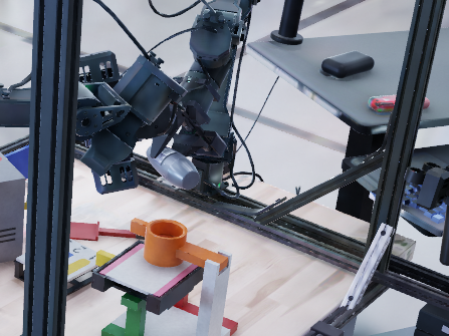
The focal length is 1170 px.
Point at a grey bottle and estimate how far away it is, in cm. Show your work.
Pixel: (163, 164)
Endpoints: (154, 168), (170, 148)
Apparent span = √((170 - 154)² + (168 - 148)²) = 26 px
Real span ≈ 4.0 cm
Depth = focal length × real span / apparent span = 1170 × 4.0 / 26 = 180.0 cm
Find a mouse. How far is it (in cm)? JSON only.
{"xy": [341, 63], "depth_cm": 235.5}
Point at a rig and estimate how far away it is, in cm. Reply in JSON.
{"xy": [202, 327], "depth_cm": 169.4}
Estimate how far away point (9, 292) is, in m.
1.832
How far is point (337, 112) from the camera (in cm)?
223.5
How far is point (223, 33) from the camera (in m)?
1.748
